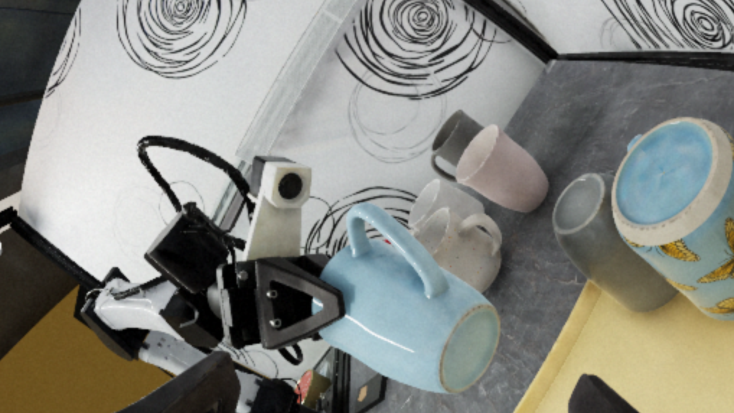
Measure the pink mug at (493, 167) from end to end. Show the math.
True size ≈ 12.2 cm
Edges: (468, 145), (537, 207)
Size in the image = √((537 - 468)² + (207 - 145)²) = 93 px
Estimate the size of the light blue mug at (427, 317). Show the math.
True size ≈ 12.2 cm
Edges: (329, 261), (493, 355)
Size in the image = √((493 - 329)² + (355 - 261)²) = 189 px
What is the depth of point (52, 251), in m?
0.795
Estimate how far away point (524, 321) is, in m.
0.405
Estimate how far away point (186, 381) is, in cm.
7.7
